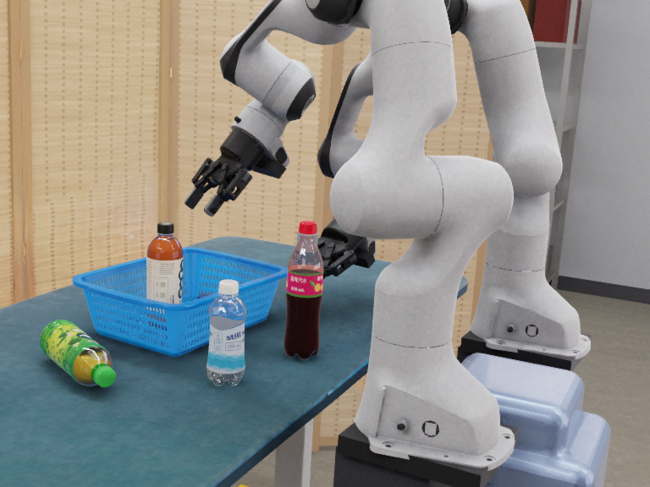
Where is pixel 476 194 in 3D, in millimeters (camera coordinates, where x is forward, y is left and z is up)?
(1154, -196, 64)

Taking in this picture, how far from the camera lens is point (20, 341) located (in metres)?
1.561

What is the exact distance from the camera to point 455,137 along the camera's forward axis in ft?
9.096

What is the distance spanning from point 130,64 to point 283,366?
1.447 meters

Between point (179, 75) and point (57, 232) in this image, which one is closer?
point (57, 232)

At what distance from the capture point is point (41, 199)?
2495 millimetres

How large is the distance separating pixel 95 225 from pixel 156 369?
128.3cm

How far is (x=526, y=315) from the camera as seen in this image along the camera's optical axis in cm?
160.7

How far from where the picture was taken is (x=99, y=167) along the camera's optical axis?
2632mm

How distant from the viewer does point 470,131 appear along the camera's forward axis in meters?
2.776

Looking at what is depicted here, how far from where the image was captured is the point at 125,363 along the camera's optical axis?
1489 millimetres

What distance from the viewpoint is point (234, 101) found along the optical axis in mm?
2733

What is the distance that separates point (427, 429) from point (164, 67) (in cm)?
185.0

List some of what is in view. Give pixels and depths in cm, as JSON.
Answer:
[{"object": "green tea bottle", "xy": [53, 336], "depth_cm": 143.7}, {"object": "soda bottle", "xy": [296, 342], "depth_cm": 153.8}, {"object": "clear water bottle", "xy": [230, 320], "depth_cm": 138.3}, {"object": "blue basket", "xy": [198, 328], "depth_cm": 154.6}]

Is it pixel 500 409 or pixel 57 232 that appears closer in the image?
pixel 500 409

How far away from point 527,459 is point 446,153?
1.559m

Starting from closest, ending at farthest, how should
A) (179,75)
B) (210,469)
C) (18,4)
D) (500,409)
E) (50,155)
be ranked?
1. (210,469)
2. (500,409)
3. (18,4)
4. (50,155)
5. (179,75)

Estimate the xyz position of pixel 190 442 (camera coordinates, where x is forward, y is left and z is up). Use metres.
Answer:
(1.219, 0.184, -0.273)
